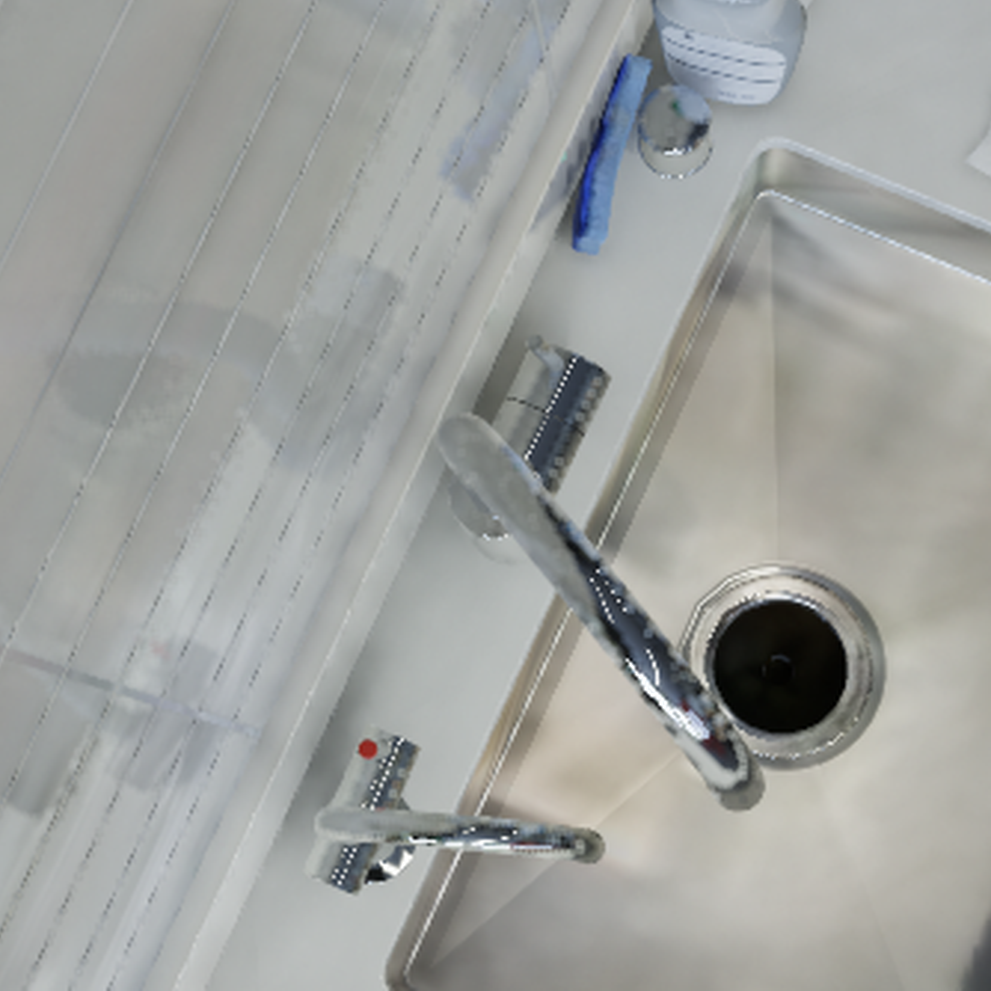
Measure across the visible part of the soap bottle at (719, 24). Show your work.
Physical size ~ 8.9 cm
Endpoints: (656, 28), (806, 20)
Size in the image = sqrt((806 - 656)**2 + (28 - 20)**2) = 150 px
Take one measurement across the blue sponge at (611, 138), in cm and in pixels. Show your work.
Physical size ~ 12.0 cm
Endpoints: (582, 252), (633, 57)
Size in the image = sqrt((633 - 582)**2 + (252 - 57)**2) = 202 px
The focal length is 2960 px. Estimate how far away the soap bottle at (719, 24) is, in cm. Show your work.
Depth = focal length * physical size / size in the image = 2960 * 8.9 / 150 = 175.6 cm
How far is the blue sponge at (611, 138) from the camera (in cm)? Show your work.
Depth = focal length * physical size / size in the image = 2960 * 12.0 / 202 = 175.8 cm
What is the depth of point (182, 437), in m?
1.20
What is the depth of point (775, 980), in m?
1.86
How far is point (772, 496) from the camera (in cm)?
192.1
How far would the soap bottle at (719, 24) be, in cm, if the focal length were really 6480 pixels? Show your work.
Depth = focal length * physical size / size in the image = 6480 * 8.9 / 150 = 384.5 cm
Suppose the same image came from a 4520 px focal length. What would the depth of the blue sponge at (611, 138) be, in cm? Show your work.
Depth = focal length * physical size / size in the image = 4520 * 12.0 / 202 = 268.5 cm
